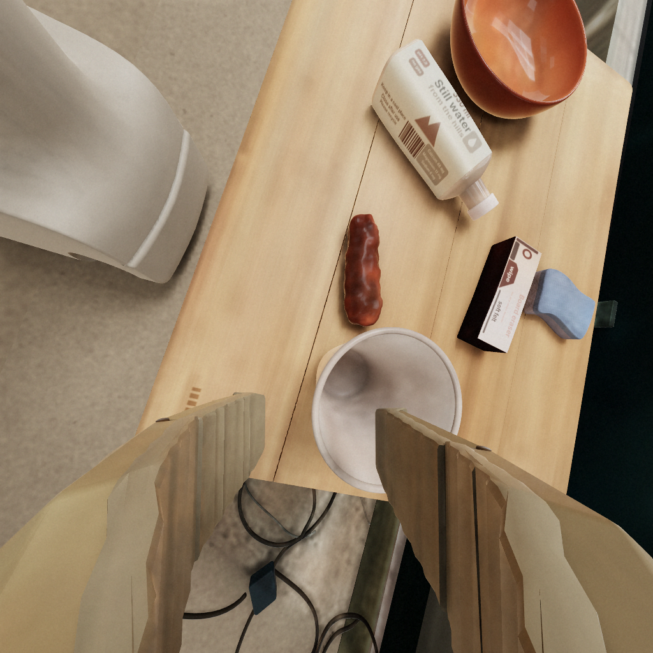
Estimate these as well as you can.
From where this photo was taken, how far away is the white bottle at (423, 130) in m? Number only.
0.234
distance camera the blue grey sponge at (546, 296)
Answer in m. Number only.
0.289
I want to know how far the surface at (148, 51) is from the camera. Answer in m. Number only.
0.616
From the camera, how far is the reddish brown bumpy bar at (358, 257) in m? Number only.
0.222
